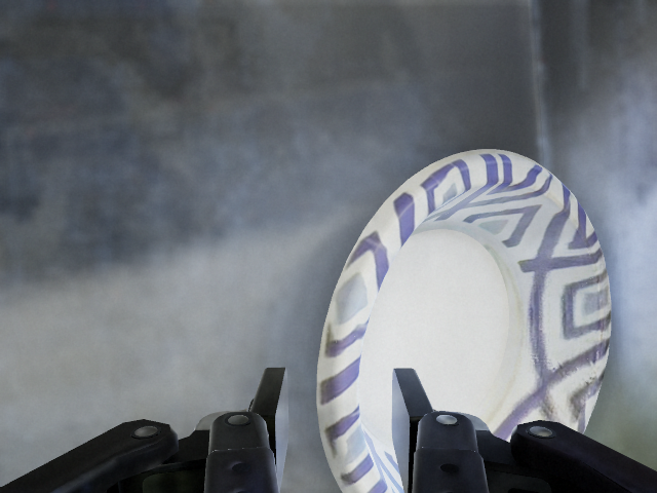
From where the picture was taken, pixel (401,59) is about 238 mm away.
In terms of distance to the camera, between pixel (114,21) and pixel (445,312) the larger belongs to pixel (445,312).
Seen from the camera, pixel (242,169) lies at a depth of 207 mm.
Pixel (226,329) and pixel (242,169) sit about 56 mm from each other.
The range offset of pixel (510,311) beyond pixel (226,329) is 72 mm.
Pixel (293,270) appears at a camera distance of 221 mm.
